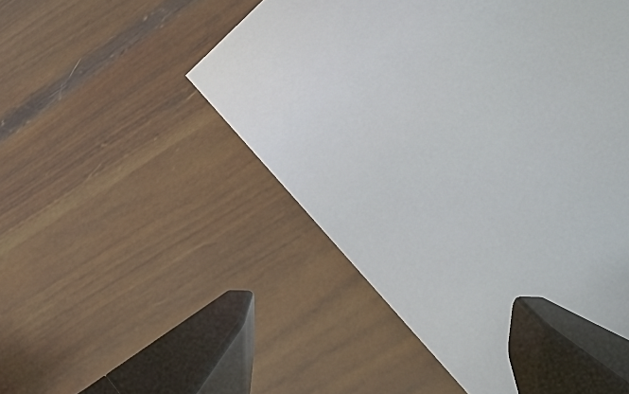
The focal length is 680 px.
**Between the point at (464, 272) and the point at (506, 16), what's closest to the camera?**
the point at (464, 272)

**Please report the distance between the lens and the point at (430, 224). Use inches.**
8.9in

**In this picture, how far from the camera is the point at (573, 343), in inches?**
3.4in

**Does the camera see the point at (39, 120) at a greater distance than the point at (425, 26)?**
yes

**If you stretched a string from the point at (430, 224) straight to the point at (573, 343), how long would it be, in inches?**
5.5in

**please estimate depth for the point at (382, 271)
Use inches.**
8.9in

